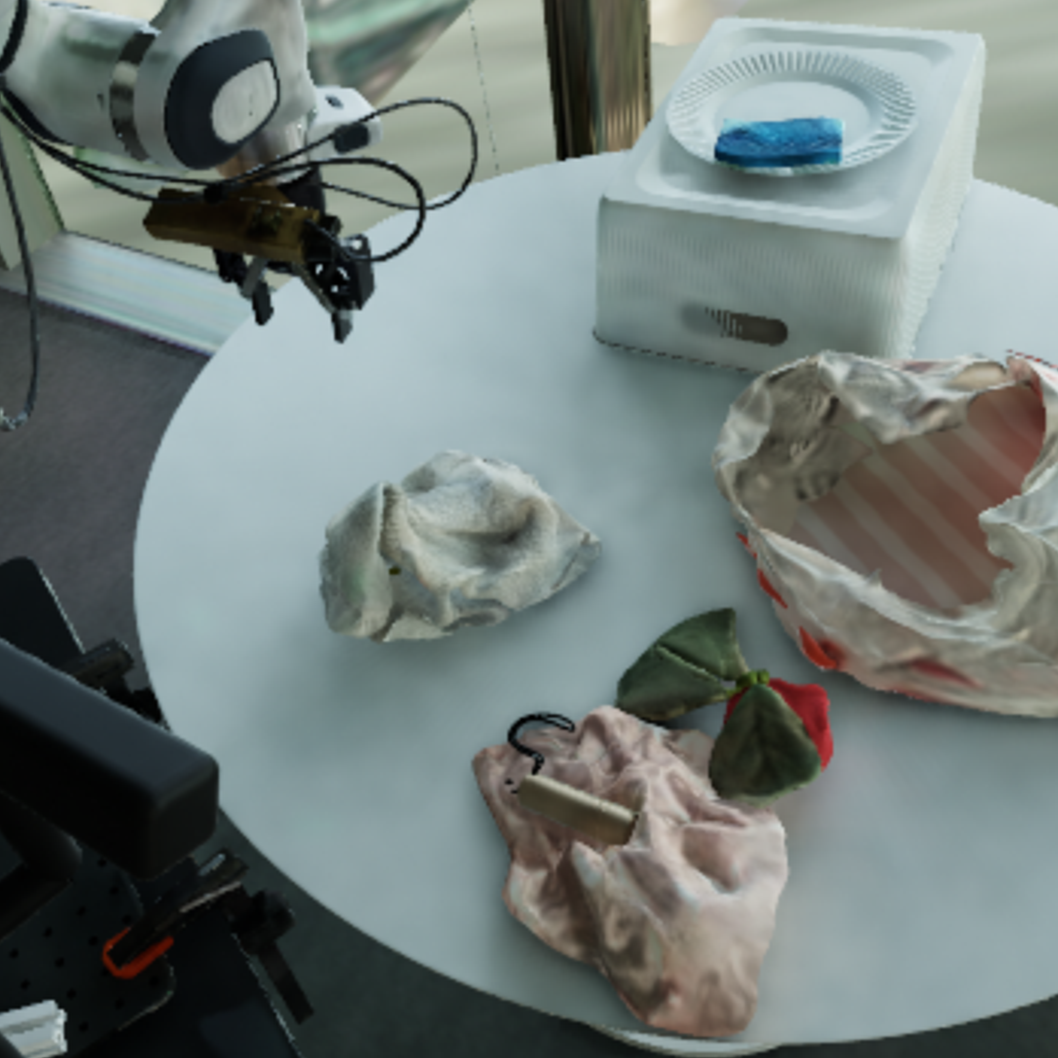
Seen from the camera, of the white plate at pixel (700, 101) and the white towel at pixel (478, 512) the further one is the white plate.
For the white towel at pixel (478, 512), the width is 0.200 m.
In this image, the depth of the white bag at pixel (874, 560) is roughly 0.975 m.
